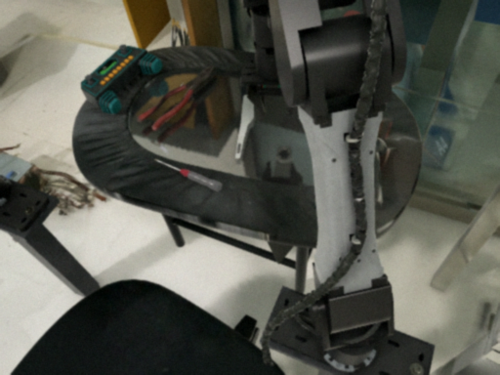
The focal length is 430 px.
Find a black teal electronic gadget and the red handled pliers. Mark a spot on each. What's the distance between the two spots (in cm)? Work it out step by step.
Black teal electronic gadget: pixel (121, 73), depth ≈ 85.0 cm
Red handled pliers: pixel (191, 86), depth ≈ 86.2 cm
Gap in the image plane ≈ 14.0 cm
Depth gap = 86.2 - 85.0 = 1.2 cm
Distance = √(gap in the image plane² + depth gap²) = √(14.0² + 1.2²) = 14.1 cm
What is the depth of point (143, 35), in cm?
159.6
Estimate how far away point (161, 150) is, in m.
0.791
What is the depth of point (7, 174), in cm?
121.5
